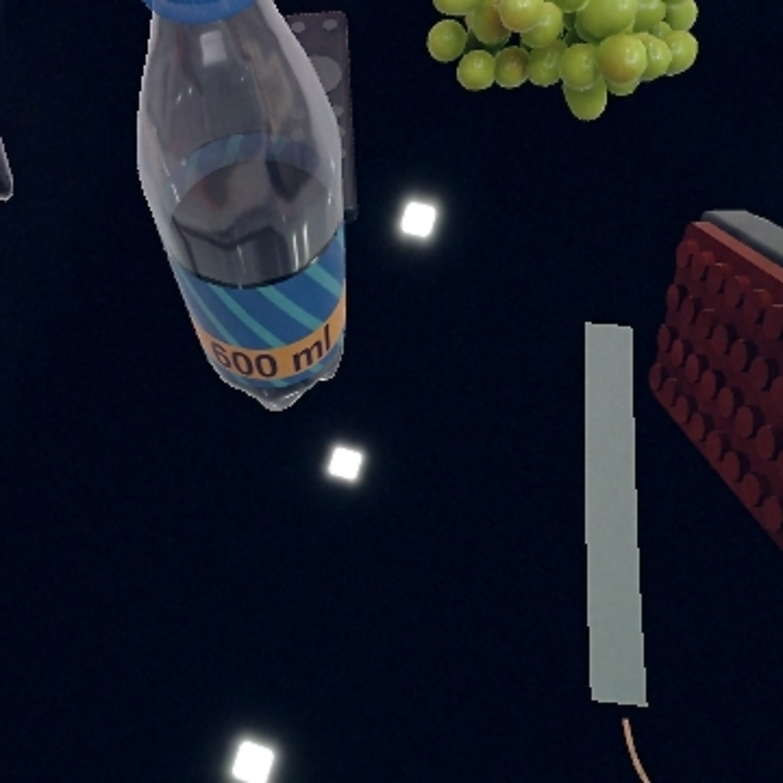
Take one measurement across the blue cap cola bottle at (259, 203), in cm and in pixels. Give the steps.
Actual size ≈ 6.0 cm
Opposite edges: (150, 207), (343, 201)
Size in the image = √((343 - 150)² + (207 - 201)²) = 193 px
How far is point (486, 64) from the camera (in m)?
0.415
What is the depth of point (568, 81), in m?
0.390
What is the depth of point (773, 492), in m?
0.074
